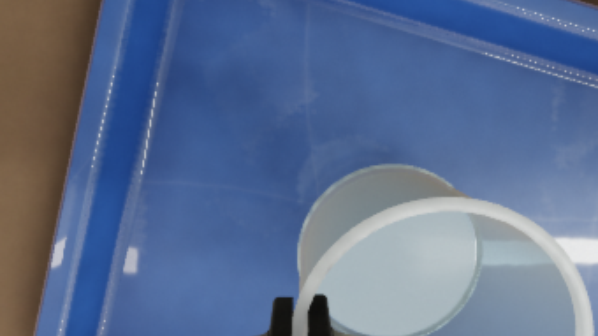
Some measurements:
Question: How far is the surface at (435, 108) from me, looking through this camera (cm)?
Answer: 28.3 centimetres

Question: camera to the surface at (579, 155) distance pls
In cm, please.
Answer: 28.7 centimetres

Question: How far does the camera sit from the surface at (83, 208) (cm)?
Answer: 26.1 centimetres

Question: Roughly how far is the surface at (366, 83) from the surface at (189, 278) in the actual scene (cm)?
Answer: 13.6 centimetres

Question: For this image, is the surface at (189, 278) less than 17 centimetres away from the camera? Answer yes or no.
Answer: no

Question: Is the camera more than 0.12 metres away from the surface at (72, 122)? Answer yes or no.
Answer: yes

